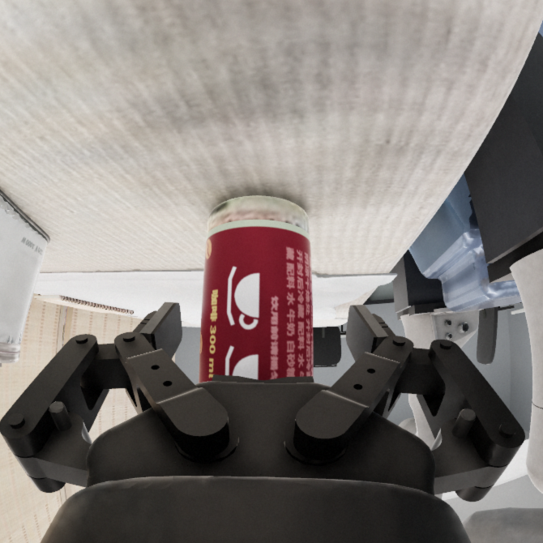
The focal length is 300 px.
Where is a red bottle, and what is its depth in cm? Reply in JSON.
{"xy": [245, 265], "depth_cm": 12.4}
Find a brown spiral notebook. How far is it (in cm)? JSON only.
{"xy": [84, 303], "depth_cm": 55.5}
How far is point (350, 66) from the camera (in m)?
0.067
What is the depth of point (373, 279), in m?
0.298
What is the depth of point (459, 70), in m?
0.061
